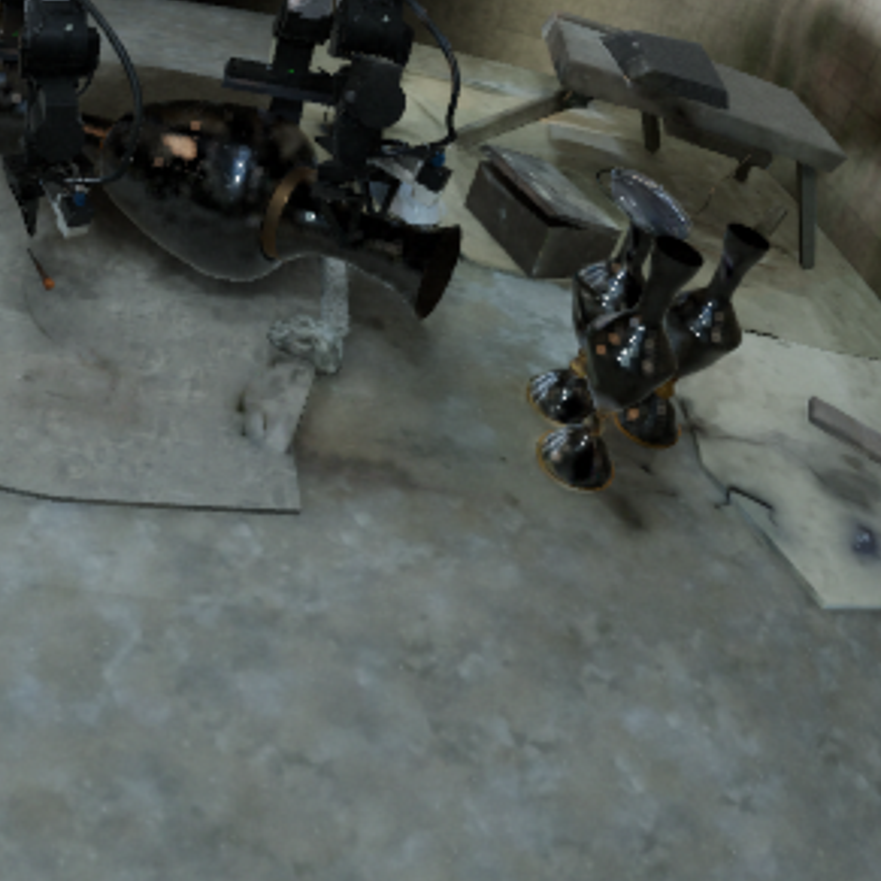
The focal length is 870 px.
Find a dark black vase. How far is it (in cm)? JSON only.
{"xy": [225, 198], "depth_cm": 100.2}
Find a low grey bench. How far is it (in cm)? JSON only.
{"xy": [703, 119], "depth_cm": 145.5}
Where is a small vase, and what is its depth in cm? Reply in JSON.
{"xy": [616, 337], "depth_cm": 90.4}
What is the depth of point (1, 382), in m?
0.91
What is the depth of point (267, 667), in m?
0.74
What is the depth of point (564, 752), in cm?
73.2
